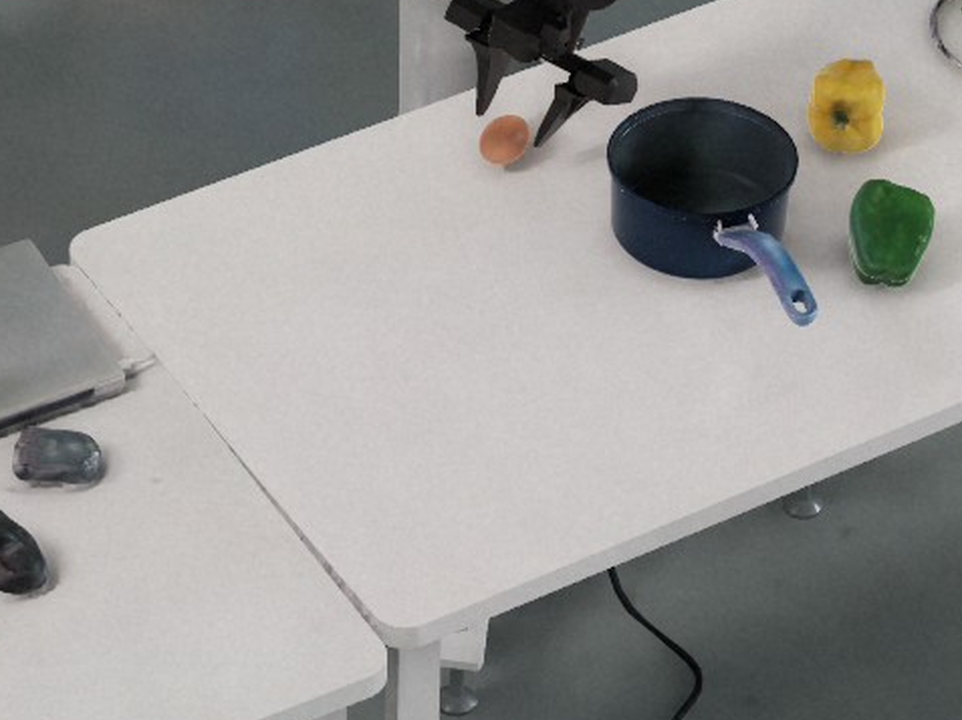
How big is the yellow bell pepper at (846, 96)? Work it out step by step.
True size ≈ 9.3 cm
Edge pixels: (846, 58), (846, 153)
Apparent size = 153 − 58 = 95 px
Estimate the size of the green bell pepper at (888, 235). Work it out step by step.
True size ≈ 9.5 cm
Edge pixels: (882, 284), (896, 183)
Apparent size = √((896 − 882)² + (284 − 183)²) = 102 px
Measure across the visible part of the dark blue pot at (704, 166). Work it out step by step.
True size ≈ 16.1 cm
Edge pixels: (613, 229), (788, 206)
Apparent size = √((788 − 613)² + (229 − 206)²) = 177 px
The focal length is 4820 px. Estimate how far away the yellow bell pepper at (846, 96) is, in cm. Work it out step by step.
Depth = focal length × true size / apparent size = 4820 × 9.3 / 95 = 471.9 cm
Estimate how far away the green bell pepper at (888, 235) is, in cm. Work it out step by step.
Depth = focal length × true size / apparent size = 4820 × 9.5 / 102 = 448.9 cm
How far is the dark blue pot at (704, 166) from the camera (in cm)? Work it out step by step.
Depth = focal length × true size / apparent size = 4820 × 16.1 / 177 = 438.4 cm
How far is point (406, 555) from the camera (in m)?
4.099
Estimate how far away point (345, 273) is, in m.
4.384
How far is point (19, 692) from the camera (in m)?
3.972
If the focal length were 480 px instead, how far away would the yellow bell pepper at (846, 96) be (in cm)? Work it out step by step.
Depth = focal length × true size / apparent size = 480 × 9.3 / 95 = 47.0 cm
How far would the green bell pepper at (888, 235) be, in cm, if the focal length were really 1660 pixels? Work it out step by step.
Depth = focal length × true size / apparent size = 1660 × 9.5 / 102 = 154.6 cm
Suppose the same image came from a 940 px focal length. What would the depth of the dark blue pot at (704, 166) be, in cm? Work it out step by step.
Depth = focal length × true size / apparent size = 940 × 16.1 / 177 = 85.5 cm
